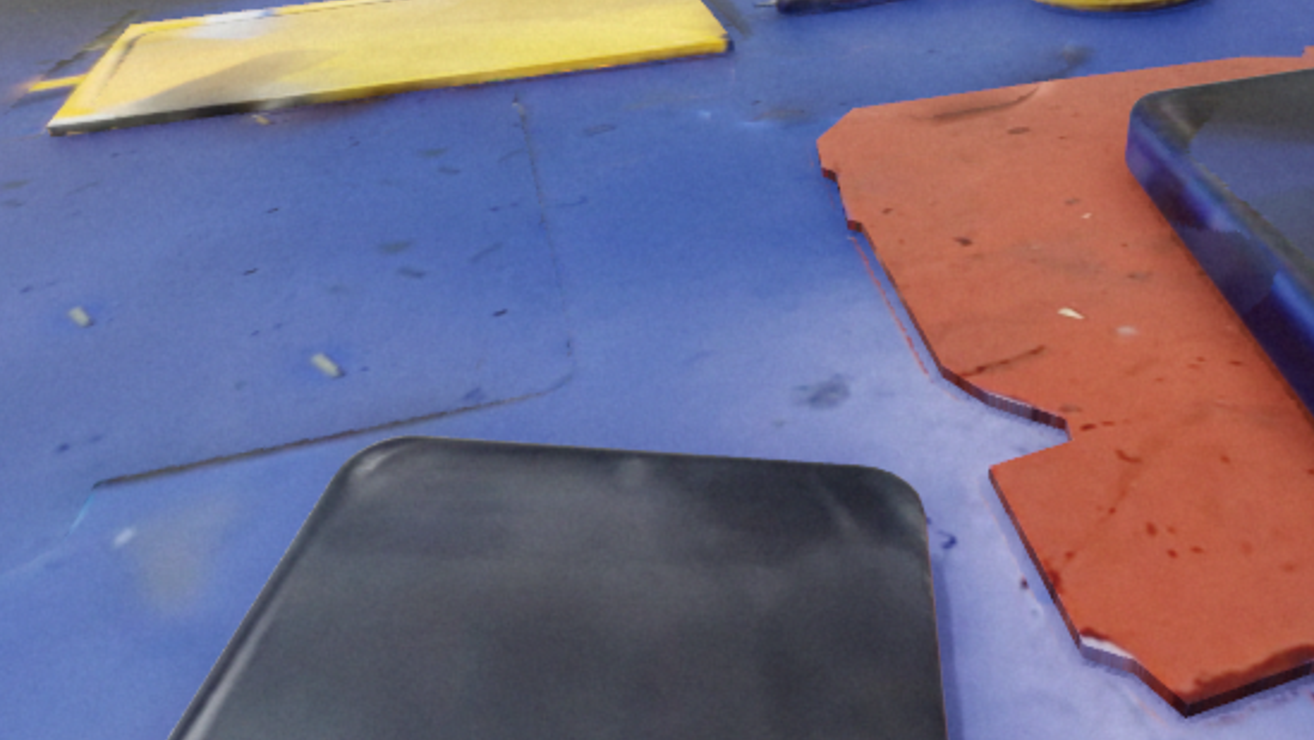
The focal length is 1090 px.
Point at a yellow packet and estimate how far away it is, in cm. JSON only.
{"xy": [276, 75], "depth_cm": 28.8}
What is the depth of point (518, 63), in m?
0.282
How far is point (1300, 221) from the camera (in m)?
0.154
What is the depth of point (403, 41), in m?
0.306
